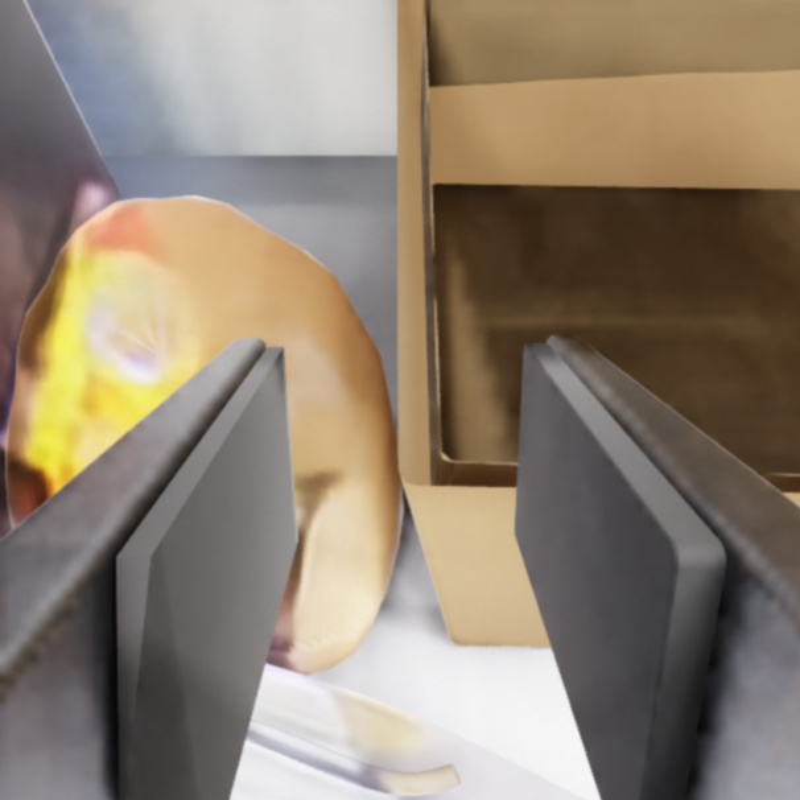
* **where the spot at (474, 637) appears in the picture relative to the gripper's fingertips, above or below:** Below.
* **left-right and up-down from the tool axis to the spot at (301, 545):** 2.4 cm to the left, then 4.7 cm down.
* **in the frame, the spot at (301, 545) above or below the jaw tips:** Below.
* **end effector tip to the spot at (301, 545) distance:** 7.6 cm.
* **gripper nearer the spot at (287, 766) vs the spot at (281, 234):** The spot at (287, 766).
